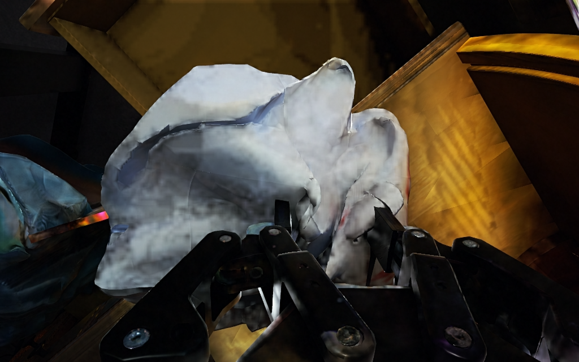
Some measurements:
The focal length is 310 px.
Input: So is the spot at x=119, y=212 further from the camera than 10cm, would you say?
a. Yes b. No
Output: a
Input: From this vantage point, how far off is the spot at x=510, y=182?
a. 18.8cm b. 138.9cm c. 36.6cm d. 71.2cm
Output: c
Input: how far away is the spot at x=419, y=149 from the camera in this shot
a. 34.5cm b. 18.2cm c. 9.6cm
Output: a
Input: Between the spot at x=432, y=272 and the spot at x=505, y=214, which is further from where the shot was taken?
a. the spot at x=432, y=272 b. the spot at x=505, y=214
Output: b
